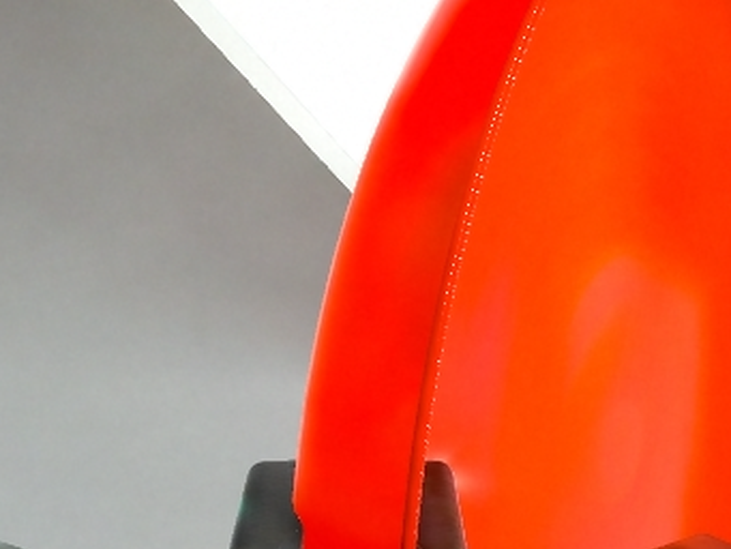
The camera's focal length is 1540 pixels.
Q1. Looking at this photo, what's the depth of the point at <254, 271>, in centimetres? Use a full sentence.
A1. The z-distance from the camera to the point at <254, 271> is 38.2 cm.

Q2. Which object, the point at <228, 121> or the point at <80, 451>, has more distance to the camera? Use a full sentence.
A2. Of the point at <228, 121> and the point at <80, 451>, the more distant from the viewpoint is the point at <80, 451>.

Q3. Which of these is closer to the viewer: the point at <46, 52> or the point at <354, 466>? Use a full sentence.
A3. Looking at the point at <46, 52> and the point at <354, 466>, what sits nearer the lens is the point at <354, 466>.

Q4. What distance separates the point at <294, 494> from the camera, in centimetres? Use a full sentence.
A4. The z-distance from the camera to the point at <294, 494> is 16.0 cm.

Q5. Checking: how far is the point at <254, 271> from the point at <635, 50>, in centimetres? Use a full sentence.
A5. A straight line from the point at <254, 271> to the point at <635, 50> would be 17.4 cm long.

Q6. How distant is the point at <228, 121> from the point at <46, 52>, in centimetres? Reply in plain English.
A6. Straight-line distance, the point at <46, 52> to the point at <228, 121>: 4.3 cm.

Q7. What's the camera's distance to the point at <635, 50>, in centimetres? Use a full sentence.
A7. Seen from the camera, the point at <635, 50> lies at a depth of 22.4 cm.

